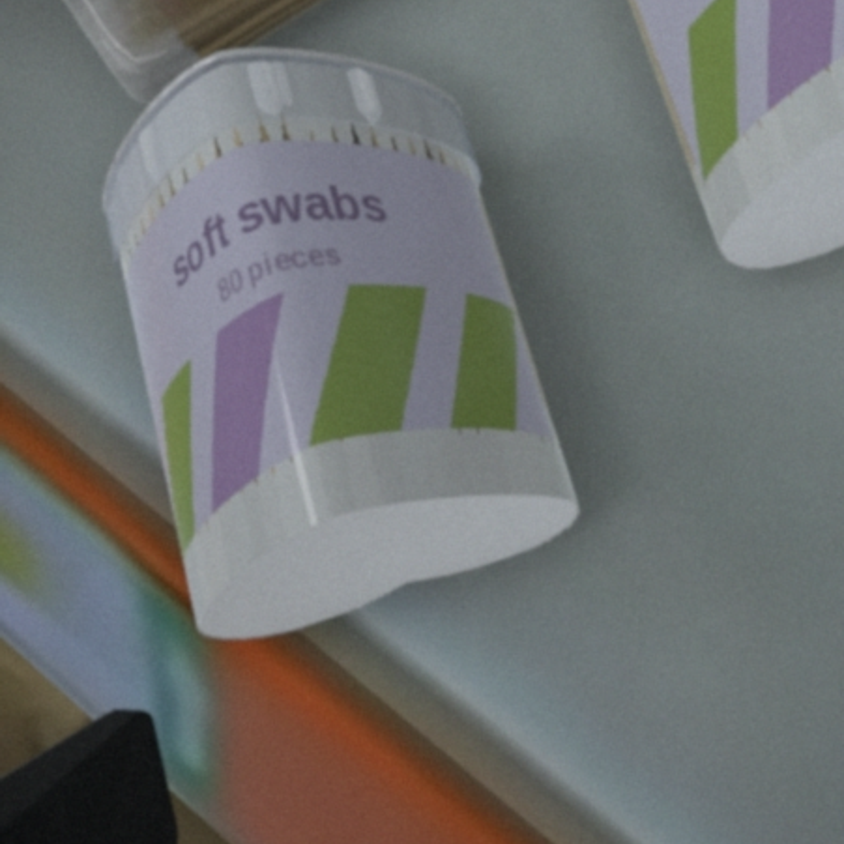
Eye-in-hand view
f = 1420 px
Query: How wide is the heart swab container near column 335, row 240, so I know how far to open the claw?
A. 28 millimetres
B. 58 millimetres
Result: B
